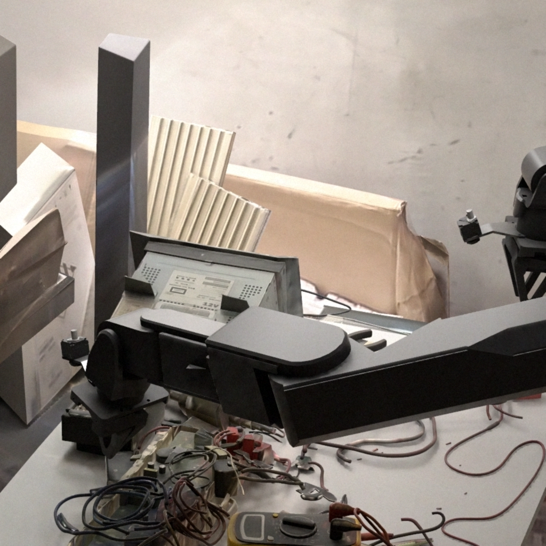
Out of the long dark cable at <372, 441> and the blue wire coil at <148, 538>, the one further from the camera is the long dark cable.
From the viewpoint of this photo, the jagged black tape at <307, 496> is 8.6 ft away.
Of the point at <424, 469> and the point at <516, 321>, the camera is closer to the point at <516, 321>.
